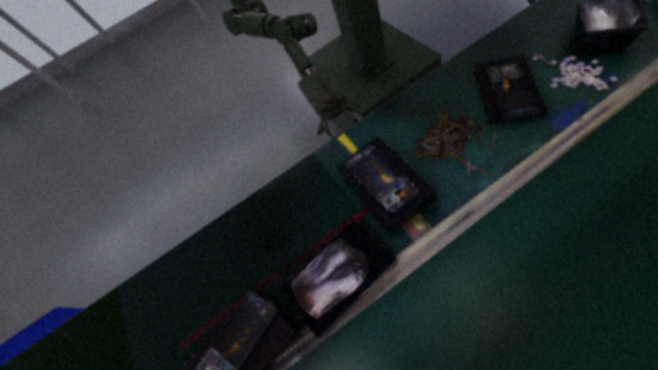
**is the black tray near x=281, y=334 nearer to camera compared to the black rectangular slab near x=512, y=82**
Yes

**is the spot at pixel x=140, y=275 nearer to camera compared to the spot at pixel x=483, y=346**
No

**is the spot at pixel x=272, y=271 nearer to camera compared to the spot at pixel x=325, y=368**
No

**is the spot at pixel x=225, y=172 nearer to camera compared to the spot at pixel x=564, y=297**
No

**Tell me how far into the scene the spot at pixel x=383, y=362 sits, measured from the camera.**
Around 45.7 cm

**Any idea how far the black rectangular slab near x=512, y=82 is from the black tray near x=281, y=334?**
Around 73.2 cm

